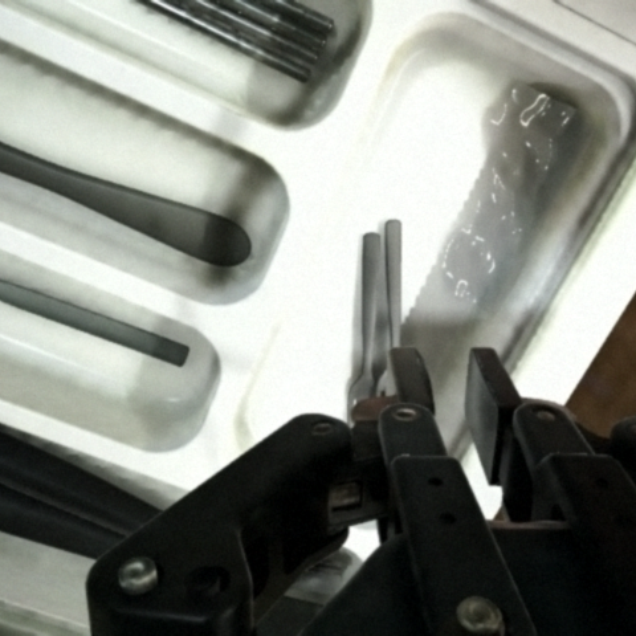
- What's the vertical misalignment between the gripper heading and the spot at (135, 192), seen in the wrist cam, in centimetres? Round it.
- 4 cm up
- gripper cam: up or down to line up with the clear bag at (533, 122)?
- up
- the fork at (394, 264) less than 5 cm from the end effector fingertips
Yes or no?
- no
